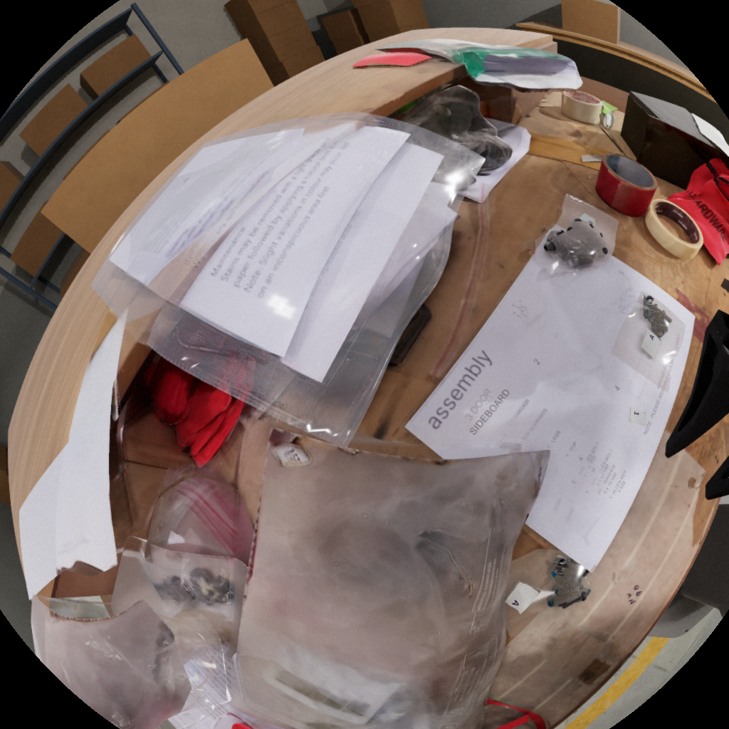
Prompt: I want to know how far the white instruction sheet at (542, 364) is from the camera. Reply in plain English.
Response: It's roughly 9.5 inches from the lens.

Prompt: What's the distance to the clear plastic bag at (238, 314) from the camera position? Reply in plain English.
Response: Looks like 6.6 inches.

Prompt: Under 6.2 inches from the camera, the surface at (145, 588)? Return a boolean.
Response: false

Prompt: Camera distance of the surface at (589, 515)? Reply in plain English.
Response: Looks like 7.0 inches.

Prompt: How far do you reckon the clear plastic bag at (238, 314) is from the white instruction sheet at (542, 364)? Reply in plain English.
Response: The distance is about 9.8 inches.

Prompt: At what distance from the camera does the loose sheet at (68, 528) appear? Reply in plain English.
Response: Its depth is about 5.1 inches.

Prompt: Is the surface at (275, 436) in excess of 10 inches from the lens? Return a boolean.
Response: false

